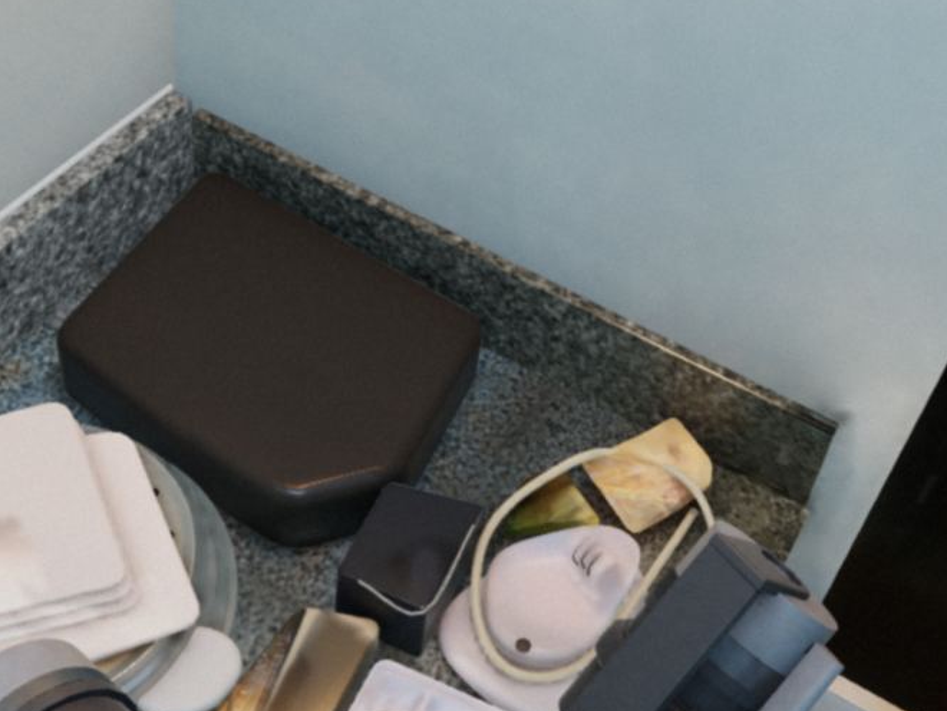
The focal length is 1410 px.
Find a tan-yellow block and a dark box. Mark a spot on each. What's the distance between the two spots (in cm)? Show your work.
Tan-yellow block: pixel (634, 474), depth ≈ 107.6 cm
Dark box: pixel (238, 333), depth ≈ 107.9 cm
Offset across the image ≈ 32.1 cm
Depth offset = 107.9 − 107.6 = 0.3 cm
Total distance = √(offset across the image² + depth offset²) = √(32.1² + 0.3²) = 32.1 cm
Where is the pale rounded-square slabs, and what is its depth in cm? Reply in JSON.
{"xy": [22, 494], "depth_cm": 88.4}
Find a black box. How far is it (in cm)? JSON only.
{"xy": [425, 559], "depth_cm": 96.8}
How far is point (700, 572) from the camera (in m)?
0.616
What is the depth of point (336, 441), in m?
1.023
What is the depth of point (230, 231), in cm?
115.2
